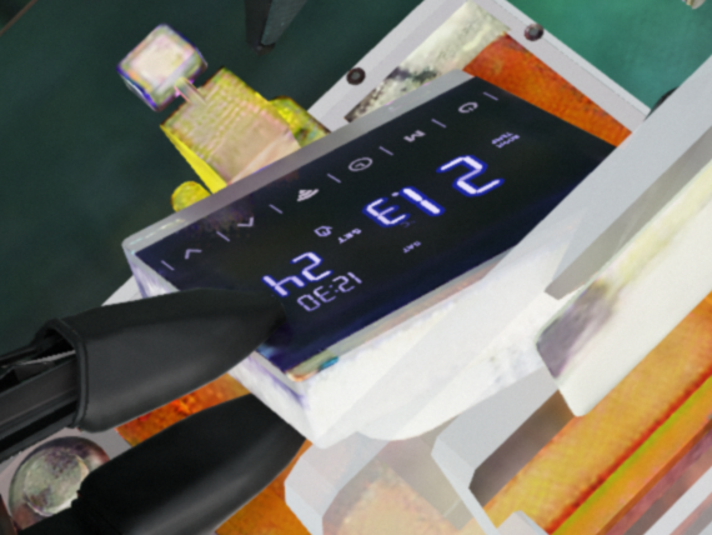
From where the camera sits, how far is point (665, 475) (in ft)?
1.779

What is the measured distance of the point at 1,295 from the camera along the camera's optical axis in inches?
26.81

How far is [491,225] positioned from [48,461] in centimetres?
12.8

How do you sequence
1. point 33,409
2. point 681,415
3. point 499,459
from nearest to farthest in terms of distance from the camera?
1. point 33,409
2. point 681,415
3. point 499,459

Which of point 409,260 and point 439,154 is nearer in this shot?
point 409,260

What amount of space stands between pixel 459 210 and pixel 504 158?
20 millimetres

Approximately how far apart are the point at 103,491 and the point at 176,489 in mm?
17

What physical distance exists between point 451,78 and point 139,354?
5.01 inches

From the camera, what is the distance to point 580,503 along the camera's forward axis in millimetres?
545

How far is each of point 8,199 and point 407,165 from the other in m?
0.166

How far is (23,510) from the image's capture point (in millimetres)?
589

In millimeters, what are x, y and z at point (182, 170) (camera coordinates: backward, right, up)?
(-688, -45, 25)

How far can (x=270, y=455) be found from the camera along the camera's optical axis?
20.06 inches

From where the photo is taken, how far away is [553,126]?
0.550 m

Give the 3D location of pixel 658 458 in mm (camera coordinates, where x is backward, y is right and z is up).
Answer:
(-541, 62, -39)

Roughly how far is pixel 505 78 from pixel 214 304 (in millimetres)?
122

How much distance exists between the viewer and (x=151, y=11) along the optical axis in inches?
27.42

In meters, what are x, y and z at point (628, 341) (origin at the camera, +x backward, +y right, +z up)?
(-0.337, 0.035, -0.009)

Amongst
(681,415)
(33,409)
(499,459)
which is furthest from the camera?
(499,459)

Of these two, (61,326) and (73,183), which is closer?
(61,326)

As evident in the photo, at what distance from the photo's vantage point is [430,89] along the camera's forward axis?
584 mm

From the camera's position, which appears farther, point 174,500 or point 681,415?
point 681,415

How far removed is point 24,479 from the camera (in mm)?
593
